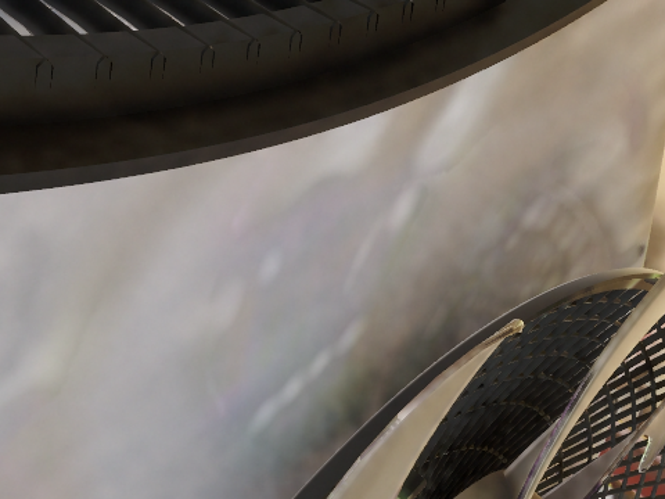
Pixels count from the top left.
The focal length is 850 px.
How far are the spot at (395, 233) and the spot at (168, 129) from each other in metres? Roughly is fine.
=> A string stretched from the spot at (395, 233) to the spot at (168, 129) would measure 0.20m.
What's the length of the vector from the spot at (403, 365) to the spot at (626, 347) in metres? Roughly is fine.
=> The distance separating the spot at (403, 365) and the spot at (626, 347) is roughly 0.09m.
The spot at (626, 347) vs the spot at (9, 334): how much deeper into the scene is the first in metres? Roughly is fine.
=> The front-to-back separation from the spot at (9, 334) back to the spot at (626, 347) is 0.08m.
